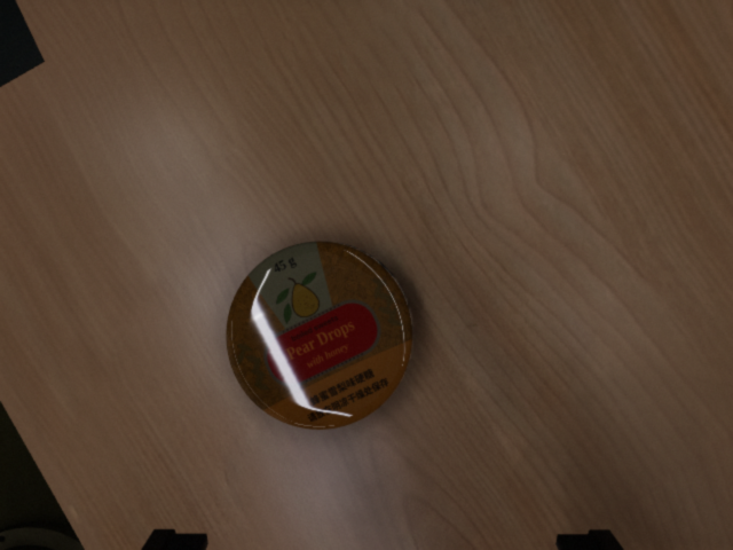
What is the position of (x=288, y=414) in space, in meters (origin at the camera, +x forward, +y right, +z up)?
(0.155, -0.029, -0.051)

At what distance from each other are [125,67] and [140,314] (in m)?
0.109

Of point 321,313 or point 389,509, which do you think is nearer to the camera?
point 321,313

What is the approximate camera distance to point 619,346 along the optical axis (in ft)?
0.574

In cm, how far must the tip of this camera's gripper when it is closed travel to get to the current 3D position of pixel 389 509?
7.1

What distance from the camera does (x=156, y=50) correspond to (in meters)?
0.187

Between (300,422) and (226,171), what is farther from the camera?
(226,171)

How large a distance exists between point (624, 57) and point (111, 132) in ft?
0.731

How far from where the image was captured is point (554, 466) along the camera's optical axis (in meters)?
0.174

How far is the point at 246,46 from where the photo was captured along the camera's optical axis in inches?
7.32

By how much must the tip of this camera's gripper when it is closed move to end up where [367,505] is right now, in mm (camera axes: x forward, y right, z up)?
(63, -3, -32)

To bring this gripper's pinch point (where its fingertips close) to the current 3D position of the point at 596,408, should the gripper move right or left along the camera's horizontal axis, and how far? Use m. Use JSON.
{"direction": "right", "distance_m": 0.091}

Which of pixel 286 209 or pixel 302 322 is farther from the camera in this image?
pixel 286 209

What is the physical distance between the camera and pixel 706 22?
7.03 inches

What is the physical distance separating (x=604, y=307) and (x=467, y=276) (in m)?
0.057

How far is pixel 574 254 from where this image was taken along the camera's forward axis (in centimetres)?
17.7

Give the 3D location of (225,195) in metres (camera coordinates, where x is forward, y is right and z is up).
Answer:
(0.184, -0.061, 0.034)

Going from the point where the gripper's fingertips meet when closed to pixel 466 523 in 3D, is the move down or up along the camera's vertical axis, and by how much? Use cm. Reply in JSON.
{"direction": "down", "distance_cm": 3.8}

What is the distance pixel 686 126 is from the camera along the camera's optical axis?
0.581 feet

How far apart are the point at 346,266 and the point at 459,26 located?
4.59 inches

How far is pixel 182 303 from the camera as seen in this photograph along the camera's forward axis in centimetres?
18.3

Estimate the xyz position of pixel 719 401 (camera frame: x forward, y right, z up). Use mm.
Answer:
(172, 143, -51)

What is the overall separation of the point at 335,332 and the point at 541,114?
12.6 centimetres

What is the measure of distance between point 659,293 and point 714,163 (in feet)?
0.194

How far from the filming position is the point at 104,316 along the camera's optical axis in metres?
0.184
